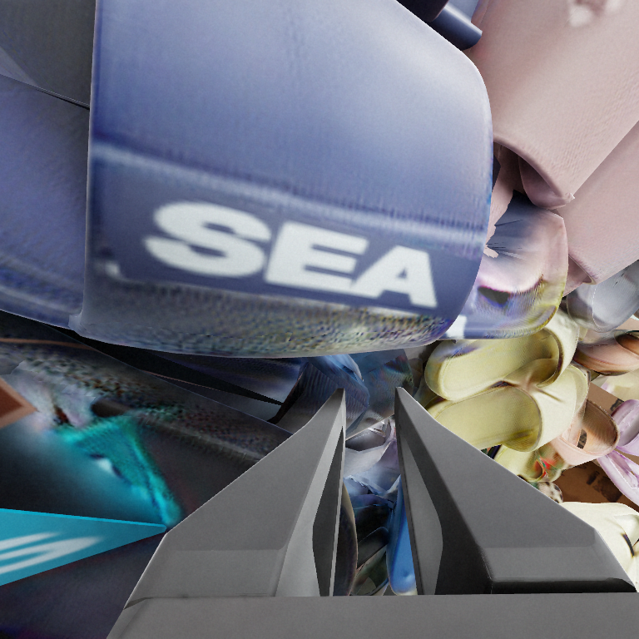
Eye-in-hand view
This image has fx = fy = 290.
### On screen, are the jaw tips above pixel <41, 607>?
Yes.

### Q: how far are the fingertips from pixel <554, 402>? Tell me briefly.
About 12.8 in.

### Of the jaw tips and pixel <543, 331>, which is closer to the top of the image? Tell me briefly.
Pixel <543, 331> is nearer the top of the image than the jaw tips.

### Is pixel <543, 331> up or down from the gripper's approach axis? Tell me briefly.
Shift down.

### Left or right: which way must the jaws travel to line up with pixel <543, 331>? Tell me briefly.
Right, that's it.

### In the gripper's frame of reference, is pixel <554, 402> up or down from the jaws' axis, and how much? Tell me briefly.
You'd move 6.1 in down.

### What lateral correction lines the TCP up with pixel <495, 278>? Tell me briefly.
2.7 in right, more or less.

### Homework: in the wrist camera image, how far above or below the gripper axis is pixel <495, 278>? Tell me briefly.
Offset is 1.3 in up.

